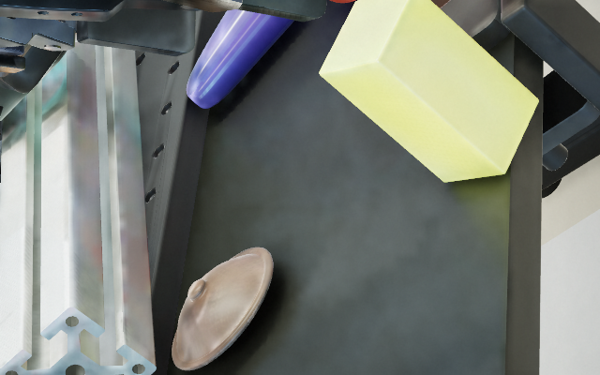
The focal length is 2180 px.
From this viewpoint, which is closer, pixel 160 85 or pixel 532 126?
pixel 532 126

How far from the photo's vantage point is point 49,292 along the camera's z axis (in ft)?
2.440

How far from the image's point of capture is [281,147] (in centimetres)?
80.2

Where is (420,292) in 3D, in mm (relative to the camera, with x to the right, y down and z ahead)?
(37, 33, 674)

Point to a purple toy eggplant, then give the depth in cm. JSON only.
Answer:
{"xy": [233, 54], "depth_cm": 84.4}

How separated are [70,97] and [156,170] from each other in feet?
0.142

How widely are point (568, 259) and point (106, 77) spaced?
1.076 m

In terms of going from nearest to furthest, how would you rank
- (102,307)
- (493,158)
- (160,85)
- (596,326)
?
(493,158)
(102,307)
(160,85)
(596,326)

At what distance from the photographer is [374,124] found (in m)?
0.760

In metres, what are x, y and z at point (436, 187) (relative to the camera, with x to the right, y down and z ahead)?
(0.044, 0.000, 0.704)

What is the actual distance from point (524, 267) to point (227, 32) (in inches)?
9.06

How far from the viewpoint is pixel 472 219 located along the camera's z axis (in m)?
0.676

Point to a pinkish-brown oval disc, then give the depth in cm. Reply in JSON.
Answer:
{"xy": [246, 277], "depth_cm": 73.4}

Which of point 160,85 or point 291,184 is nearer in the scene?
point 291,184

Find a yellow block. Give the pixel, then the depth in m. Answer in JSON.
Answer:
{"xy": [436, 87], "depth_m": 0.662}

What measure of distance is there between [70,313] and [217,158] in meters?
0.130

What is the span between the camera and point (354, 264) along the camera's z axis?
71.3 cm

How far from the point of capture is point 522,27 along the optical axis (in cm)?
72.1

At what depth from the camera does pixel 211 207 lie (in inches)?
32.09

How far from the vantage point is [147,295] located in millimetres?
774
